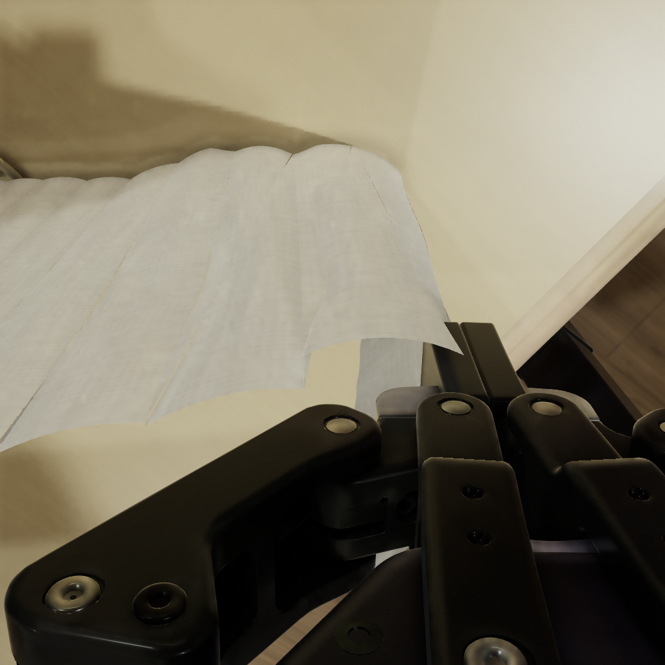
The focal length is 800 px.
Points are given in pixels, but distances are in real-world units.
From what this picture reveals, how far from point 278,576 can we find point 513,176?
0.329 metres

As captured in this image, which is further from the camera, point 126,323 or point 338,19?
point 338,19

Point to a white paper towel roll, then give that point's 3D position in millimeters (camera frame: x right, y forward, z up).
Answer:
[377,263], at (12, 203, 18)

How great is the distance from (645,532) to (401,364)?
0.487 ft

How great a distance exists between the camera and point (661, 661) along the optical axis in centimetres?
8.2

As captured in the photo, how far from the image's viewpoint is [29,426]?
15.1 cm

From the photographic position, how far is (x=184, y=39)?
15.03 inches

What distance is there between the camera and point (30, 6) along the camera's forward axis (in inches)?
14.74

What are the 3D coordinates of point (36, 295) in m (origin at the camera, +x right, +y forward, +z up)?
(-0.089, 0.238, 0.011)

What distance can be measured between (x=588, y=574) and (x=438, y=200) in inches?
13.24

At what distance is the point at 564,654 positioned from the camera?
0.270ft

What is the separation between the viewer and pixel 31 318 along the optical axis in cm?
21.7

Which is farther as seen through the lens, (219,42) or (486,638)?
(219,42)

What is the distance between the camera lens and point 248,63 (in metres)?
0.387

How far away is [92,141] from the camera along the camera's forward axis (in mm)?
399

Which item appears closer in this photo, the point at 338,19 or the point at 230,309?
the point at 230,309

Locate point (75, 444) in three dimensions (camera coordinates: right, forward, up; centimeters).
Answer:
(-15.0, 46.4, -6.5)

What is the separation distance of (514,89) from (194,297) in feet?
0.812
